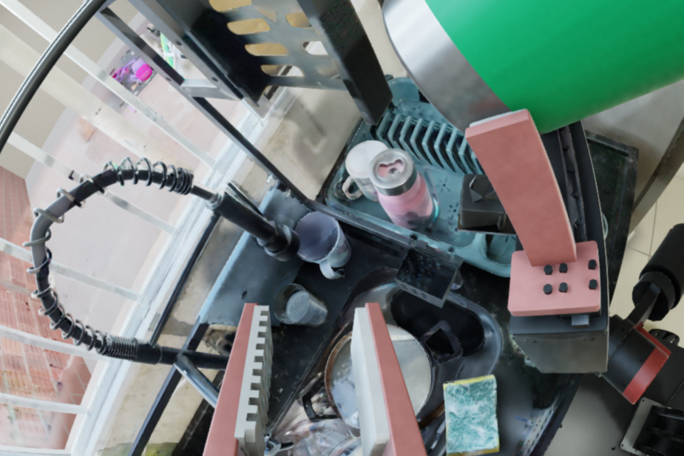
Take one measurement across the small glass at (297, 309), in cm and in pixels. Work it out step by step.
True size: about 6.3 cm
Endpoints: (287, 323), (311, 293)
Size in pixels = sqrt((311 - 287)^2 + (323 - 293)^2) = 38 px
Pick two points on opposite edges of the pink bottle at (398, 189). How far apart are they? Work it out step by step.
True size: about 8.2 cm
Endpoints: (378, 200), (423, 177)
Size in pixels = sqrt((423 - 378)^2 + (200 - 177)^2) = 51 px
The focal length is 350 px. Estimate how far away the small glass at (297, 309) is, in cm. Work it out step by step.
Distance from the camera = focal length * true size / size in pixels = 350 * 6.3 / 38 = 58.0 cm
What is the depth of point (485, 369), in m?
0.561
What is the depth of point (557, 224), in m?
0.093
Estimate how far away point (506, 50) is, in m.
0.064
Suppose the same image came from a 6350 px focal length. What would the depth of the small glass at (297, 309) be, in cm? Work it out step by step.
Distance from the camera = focal length * true size / size in pixels = 6350 * 6.3 / 38 = 1052.8 cm
